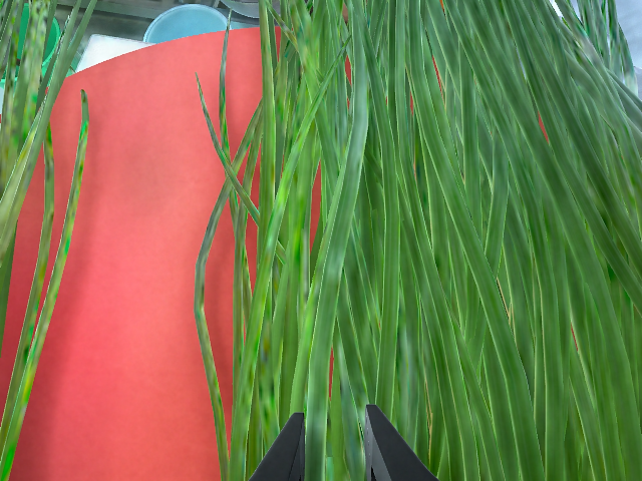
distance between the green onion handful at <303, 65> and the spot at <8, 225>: 13 centimetres
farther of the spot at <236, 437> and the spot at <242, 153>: the spot at <242, 153>
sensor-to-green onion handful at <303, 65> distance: 16 centimetres
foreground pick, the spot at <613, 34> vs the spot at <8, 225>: the spot at <8, 225>
